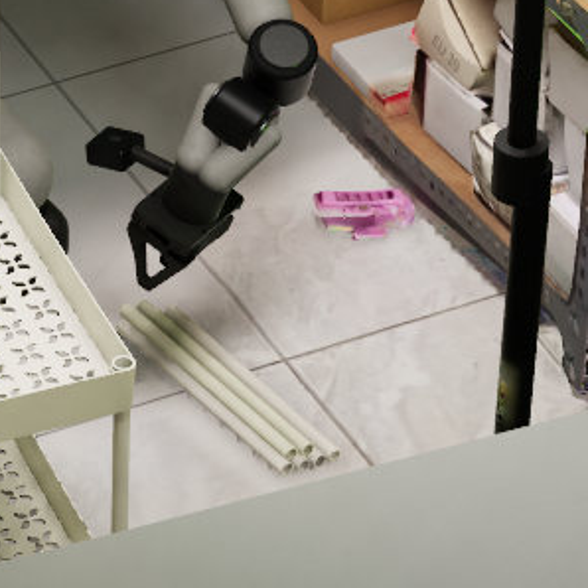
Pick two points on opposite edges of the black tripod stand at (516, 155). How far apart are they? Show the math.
True size ≈ 3.9 cm
Opposite edges: (493, 155), (548, 156)
Size in the image = √((548 − 493)² + (156 − 155)²) = 55 px
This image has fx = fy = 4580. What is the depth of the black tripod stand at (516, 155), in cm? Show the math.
Distance from the camera = focal length × true size / size in the image = 4580 × 3.9 / 55 = 324.8 cm
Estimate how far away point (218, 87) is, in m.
4.171
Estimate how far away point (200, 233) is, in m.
4.203
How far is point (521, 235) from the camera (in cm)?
330.8
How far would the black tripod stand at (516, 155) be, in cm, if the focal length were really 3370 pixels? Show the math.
Distance from the camera = focal length × true size / size in the image = 3370 × 3.9 / 55 = 239.0 cm
